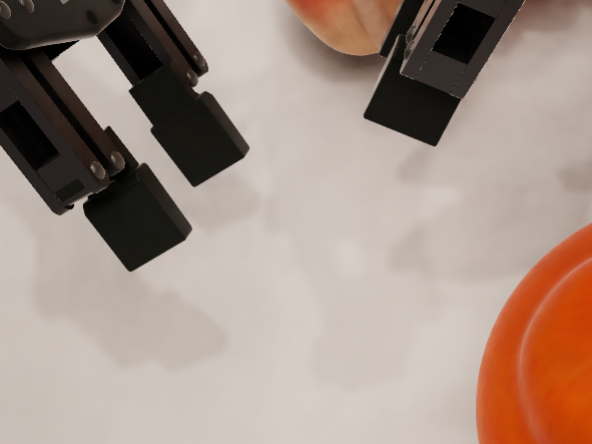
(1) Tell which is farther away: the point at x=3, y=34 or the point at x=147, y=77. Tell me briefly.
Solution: The point at x=147, y=77.
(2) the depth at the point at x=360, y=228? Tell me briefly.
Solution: About 41.6 cm.
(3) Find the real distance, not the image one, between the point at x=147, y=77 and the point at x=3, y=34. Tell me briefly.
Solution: About 7.5 cm apart.
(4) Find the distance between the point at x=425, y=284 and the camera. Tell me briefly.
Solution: It's roughly 39.9 cm from the lens.
